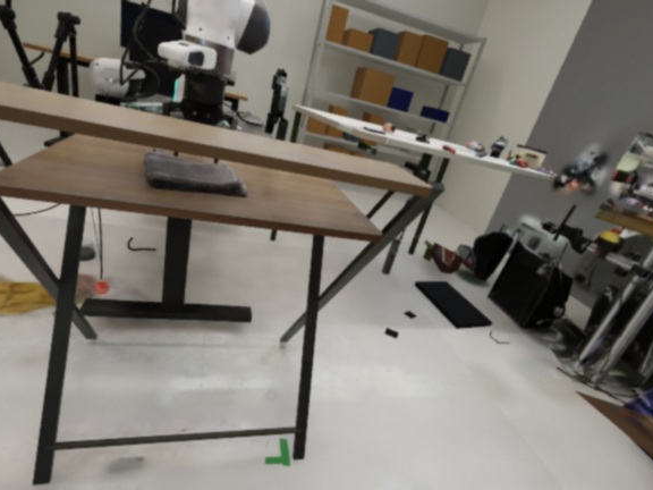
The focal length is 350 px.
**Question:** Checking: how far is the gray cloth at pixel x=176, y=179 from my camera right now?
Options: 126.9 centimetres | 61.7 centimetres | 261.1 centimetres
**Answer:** 61.7 centimetres

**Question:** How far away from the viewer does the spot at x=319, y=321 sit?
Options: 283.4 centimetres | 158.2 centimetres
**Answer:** 158.2 centimetres

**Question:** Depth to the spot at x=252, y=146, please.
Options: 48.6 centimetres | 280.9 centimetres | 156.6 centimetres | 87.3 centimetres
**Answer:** 48.6 centimetres

